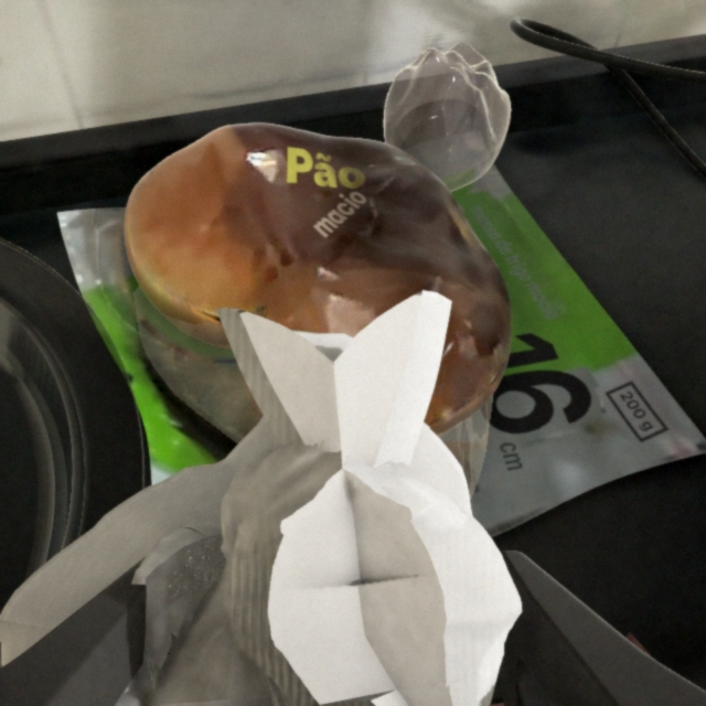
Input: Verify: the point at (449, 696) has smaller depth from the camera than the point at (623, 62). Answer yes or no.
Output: yes
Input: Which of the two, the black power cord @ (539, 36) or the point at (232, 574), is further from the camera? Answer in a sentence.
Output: Depth comparison of the black power cord @ (539, 36) and the point at (232, 574): the farther is the black power cord @ (539, 36).
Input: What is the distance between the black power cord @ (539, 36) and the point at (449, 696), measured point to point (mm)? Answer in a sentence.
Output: The estimated distance from the point at (449, 696) to the black power cord @ (539, 36) is 335 millimeters.
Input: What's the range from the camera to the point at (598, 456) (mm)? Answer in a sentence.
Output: The camera sees the point at (598, 456) at a depth of 337 millimeters.
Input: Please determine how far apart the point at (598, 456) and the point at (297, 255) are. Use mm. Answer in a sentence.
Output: Going straight from the point at (598, 456) to the point at (297, 255) covers 160 millimeters.
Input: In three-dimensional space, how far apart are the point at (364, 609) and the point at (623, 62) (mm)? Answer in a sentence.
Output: The straight-line distance between the point at (364, 609) and the point at (623, 62) is 334 millimeters.
